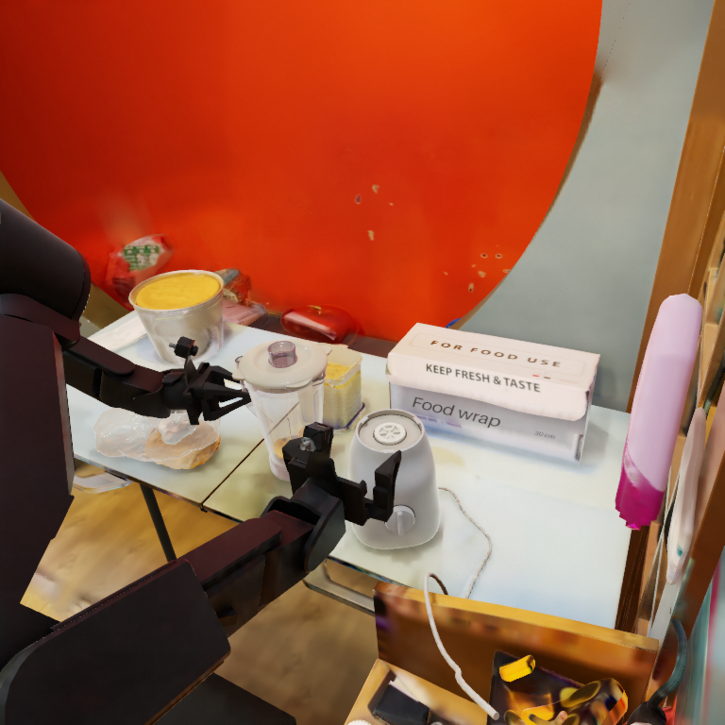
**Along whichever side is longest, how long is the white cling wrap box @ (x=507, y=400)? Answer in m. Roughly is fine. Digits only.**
0.34

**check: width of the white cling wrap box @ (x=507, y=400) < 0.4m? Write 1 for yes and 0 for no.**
1

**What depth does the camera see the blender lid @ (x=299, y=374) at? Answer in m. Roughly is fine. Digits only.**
0.88

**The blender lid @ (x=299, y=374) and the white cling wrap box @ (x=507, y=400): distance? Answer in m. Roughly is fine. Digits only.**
0.34

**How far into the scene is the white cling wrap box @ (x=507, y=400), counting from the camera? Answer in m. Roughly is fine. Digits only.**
0.96

